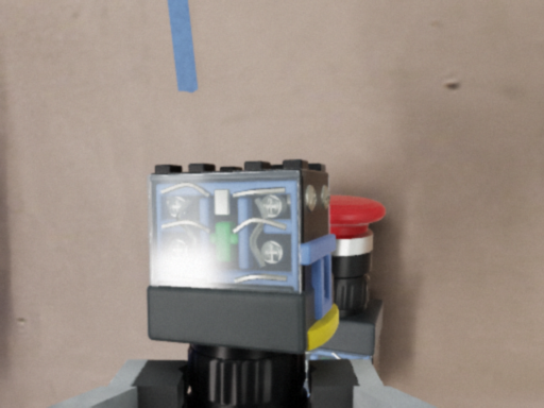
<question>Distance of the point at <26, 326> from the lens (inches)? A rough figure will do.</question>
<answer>~10 in</answer>
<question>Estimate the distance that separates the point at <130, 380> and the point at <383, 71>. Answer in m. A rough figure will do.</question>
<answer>~0.15 m</answer>
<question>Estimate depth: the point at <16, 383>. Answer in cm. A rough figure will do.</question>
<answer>~27 cm</answer>
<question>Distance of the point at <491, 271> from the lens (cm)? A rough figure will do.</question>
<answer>~19 cm</answer>
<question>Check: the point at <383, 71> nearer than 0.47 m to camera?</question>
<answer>yes</answer>
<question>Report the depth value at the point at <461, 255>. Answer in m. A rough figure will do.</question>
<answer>~0.19 m</answer>
